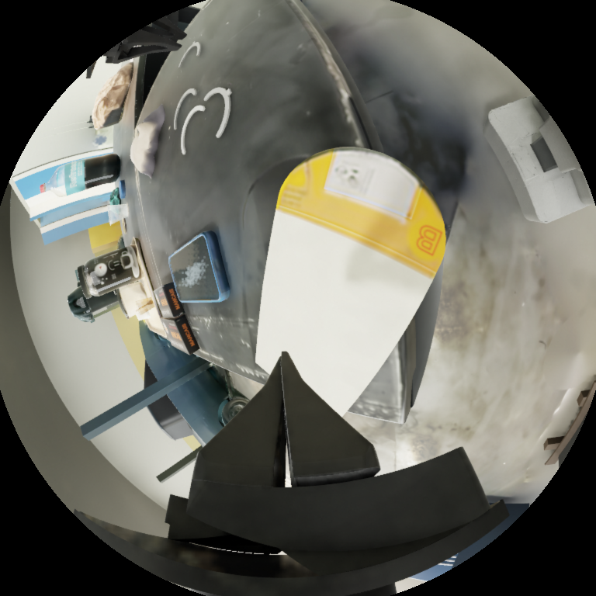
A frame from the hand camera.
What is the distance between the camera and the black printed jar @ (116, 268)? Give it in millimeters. About 405 mm.
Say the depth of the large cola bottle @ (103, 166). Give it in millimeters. Close to 408 mm.
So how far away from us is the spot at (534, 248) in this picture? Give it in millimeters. It's roughly 583 mm from the lens.
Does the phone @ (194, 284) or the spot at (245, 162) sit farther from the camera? The phone @ (194, 284) is more distant.
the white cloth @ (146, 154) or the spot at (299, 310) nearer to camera The spot at (299, 310) is closer.
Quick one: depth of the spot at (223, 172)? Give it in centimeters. 17 cm.
